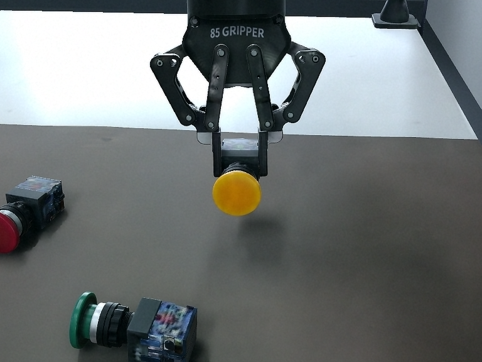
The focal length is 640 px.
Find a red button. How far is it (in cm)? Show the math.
Position in the image: (27, 210)
Edge pixels: (10, 189), (39, 228)
Apparent size = sqrt((39 - 10)^2 + (228 - 189)^2) = 49 px
Real size: about 4.1 cm
Depth = focal length * real size / apparent size = 640 * 4.1 / 49 = 53.6 cm
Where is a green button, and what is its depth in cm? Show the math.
Position in the image: (171, 342)
Edge pixels: (70, 322), (196, 335)
Apparent size = sqrt((196 - 70)^2 + (335 - 322)^2) = 127 px
Real size: about 8.2 cm
Depth = focal length * real size / apparent size = 640 * 8.2 / 127 = 41.3 cm
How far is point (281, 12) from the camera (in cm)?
47.5
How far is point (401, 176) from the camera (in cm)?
63.2
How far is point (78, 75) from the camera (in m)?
0.877
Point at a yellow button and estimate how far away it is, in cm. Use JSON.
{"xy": [236, 181], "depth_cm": 48.2}
